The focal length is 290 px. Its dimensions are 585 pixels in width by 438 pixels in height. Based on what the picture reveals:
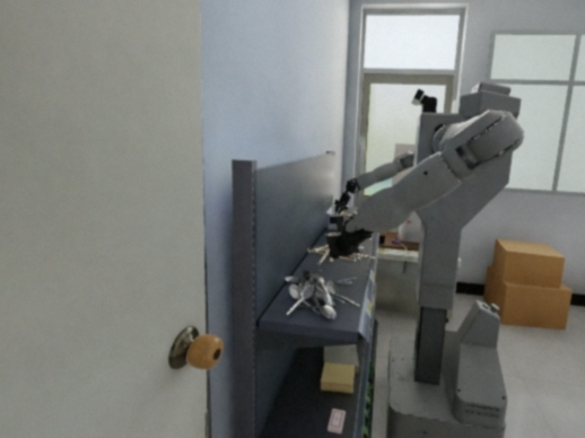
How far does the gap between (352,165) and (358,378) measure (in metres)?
1.848

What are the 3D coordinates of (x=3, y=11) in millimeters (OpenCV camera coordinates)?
(-256, -195, 304)

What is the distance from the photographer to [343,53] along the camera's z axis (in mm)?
2255

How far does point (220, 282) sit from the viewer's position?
3.052 ft

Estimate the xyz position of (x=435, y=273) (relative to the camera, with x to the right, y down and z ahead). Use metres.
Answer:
(0.666, 0.244, 1.224)

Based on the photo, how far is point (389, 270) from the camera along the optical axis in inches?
88.55

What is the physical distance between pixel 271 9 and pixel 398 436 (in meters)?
1.838

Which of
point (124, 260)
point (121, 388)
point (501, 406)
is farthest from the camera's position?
point (501, 406)

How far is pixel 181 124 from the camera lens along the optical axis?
1.682ft

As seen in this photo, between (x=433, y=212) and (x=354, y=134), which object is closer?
(x=433, y=212)

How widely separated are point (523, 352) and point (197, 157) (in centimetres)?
244.6

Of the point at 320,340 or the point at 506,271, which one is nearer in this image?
the point at 320,340

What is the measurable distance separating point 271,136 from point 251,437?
1.027 metres

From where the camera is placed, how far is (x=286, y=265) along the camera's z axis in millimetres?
1162

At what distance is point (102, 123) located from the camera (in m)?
0.401

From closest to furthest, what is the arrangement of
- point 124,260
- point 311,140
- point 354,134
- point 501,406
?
point 124,260, point 501,406, point 311,140, point 354,134

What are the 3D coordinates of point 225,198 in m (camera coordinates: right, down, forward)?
(-0.173, -0.070, 0.890)

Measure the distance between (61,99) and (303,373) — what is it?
127.3 cm

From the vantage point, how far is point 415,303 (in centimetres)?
225.4

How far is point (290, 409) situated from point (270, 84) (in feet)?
3.965

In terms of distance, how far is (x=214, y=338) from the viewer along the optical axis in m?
0.590

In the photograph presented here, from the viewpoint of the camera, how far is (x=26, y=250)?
1.192 feet

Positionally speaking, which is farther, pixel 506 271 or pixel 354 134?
pixel 354 134
